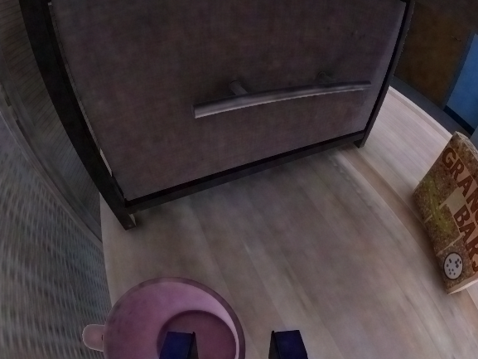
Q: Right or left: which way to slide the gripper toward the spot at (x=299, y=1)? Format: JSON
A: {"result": "right"}
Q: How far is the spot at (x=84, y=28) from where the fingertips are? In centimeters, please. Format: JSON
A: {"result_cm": 19.1}
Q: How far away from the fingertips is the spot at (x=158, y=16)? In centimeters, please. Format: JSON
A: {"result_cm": 18.7}
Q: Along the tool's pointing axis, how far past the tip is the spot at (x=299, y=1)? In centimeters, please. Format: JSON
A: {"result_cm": 7.9}
